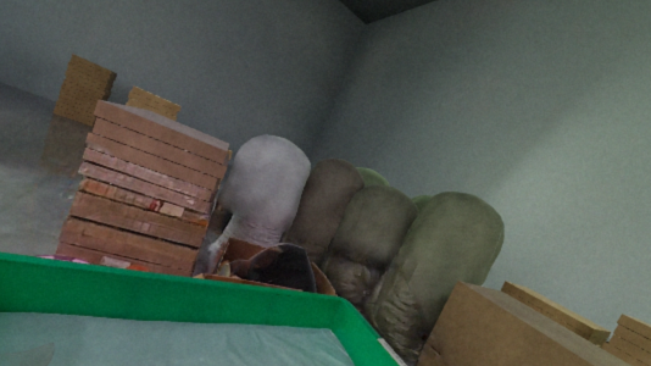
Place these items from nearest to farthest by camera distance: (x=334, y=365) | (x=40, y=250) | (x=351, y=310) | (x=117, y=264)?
(x=334, y=365), (x=351, y=310), (x=117, y=264), (x=40, y=250)

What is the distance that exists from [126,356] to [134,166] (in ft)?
2.97

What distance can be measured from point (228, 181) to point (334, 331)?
5.110 feet

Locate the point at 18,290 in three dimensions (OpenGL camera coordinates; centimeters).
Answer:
(-35.4, -12.8, -32.2)

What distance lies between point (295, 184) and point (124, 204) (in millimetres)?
1088

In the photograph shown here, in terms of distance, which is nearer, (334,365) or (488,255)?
(334,365)

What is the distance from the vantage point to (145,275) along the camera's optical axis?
0.39 m

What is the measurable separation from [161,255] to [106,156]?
417 mm

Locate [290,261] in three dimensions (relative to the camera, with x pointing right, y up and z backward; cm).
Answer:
(-15.9, -37.3, -127.3)

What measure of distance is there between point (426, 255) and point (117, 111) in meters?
1.61

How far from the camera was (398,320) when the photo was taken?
5.388 ft

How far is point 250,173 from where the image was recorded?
6.152 ft

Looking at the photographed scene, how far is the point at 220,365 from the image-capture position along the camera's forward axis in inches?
14.79

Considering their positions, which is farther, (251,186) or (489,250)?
(251,186)

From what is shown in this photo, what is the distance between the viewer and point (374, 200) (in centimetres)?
201.0

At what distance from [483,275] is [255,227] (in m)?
1.49

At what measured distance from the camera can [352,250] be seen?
6.529ft

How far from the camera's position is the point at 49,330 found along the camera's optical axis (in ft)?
1.07

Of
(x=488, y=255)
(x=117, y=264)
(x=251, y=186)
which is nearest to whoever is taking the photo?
(x=117, y=264)

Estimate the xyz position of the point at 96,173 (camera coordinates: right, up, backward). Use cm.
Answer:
(-82.2, 2.1, -104.0)

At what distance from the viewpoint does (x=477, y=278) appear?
162.5cm

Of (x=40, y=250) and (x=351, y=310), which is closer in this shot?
(x=351, y=310)

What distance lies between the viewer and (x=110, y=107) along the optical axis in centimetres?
102.1
